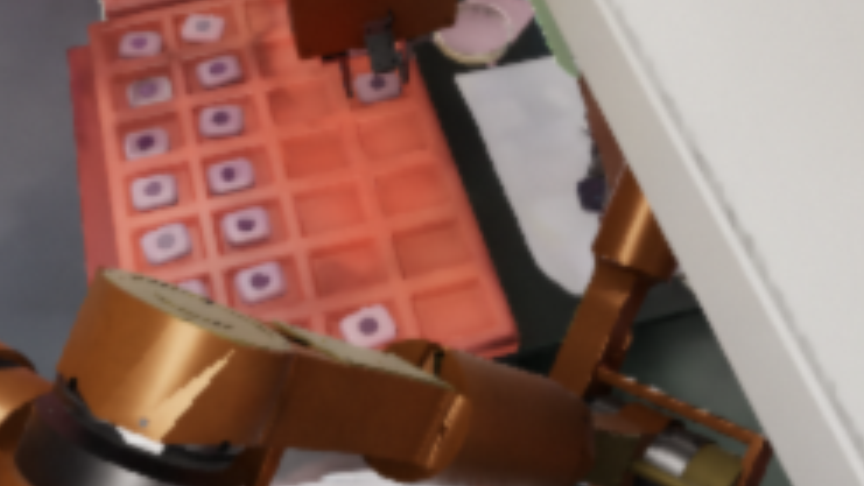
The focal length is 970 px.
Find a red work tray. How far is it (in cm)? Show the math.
Pixel: (358, 204)
Opposite edges: (115, 228), (451, 156)
Span in pixels = √((451 - 115)² + (228 - 156)²) = 344 px
Actual span ≈ 33.2 cm
Depth = focal length × actual span / span in pixels = 970 × 33.2 / 344 = 93.6 cm
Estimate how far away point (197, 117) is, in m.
1.018
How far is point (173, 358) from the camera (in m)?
0.303
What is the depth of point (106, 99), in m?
1.025
